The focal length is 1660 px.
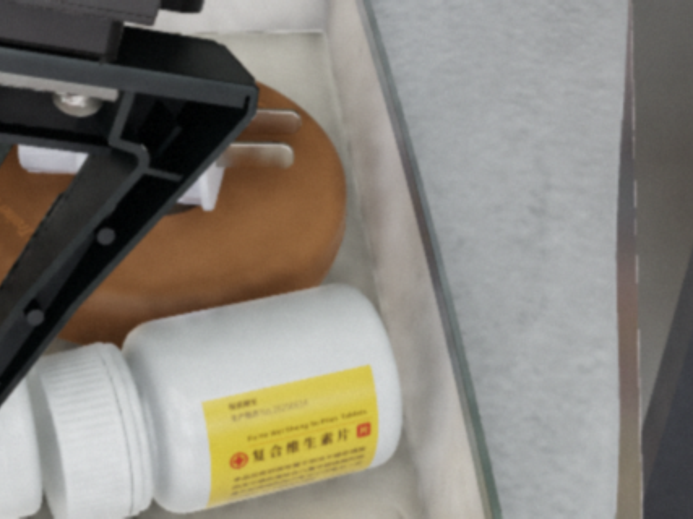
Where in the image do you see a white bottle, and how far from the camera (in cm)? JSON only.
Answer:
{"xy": [236, 367], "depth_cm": 29.7}

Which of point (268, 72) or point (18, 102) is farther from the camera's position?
point (268, 72)

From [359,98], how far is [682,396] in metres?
0.549

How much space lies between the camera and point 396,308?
13.84 inches

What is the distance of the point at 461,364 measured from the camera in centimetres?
30.0

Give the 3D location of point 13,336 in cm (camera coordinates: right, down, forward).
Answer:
(-5.2, 1.2, 25.9)

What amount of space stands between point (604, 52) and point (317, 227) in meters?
0.131

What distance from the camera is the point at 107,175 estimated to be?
0.241 metres

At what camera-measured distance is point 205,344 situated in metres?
0.299

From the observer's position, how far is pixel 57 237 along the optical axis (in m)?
0.247

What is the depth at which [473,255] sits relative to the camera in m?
0.386

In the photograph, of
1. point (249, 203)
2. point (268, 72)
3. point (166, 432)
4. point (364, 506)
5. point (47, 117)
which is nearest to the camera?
point (47, 117)

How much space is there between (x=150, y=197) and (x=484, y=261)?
0.152 m

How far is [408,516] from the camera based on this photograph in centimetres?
32.1

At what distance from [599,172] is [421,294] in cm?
9.6

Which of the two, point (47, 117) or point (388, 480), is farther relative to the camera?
point (388, 480)

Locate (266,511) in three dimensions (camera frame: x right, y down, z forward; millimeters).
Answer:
(-15, 48, 318)

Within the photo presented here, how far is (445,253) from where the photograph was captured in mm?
386
